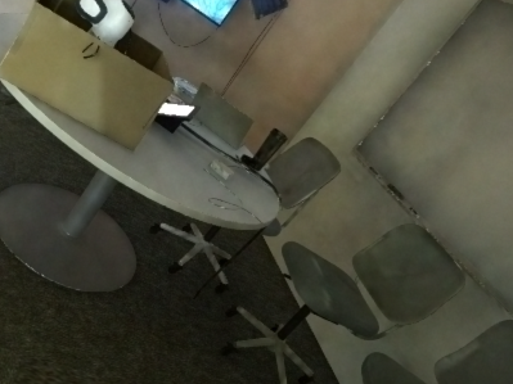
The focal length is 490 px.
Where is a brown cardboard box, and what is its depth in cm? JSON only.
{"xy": [120, 96], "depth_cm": 152.1}
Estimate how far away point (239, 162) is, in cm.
214.6
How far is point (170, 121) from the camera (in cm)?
199.5
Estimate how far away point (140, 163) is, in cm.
157.4
